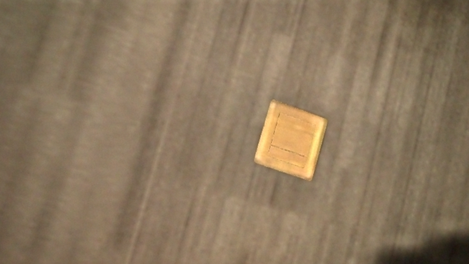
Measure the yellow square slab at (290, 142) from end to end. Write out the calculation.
Real span ~ 12.1 cm
Endpoints: (282, 171), (300, 109)
Span in pixels = sqrt((300 - 282)**2 + (171 - 109)**2) = 65 px
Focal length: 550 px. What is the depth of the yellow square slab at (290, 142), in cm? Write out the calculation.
Depth = focal length * real span / span in pixels = 550 * 12.1 / 65 = 102.4 cm
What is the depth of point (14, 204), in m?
0.875
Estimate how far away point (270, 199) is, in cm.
100.6
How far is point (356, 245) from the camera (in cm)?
105.4
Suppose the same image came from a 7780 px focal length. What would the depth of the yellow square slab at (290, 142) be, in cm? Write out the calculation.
Depth = focal length * real span / span in pixels = 7780 * 12.1 / 65 = 1448.3 cm
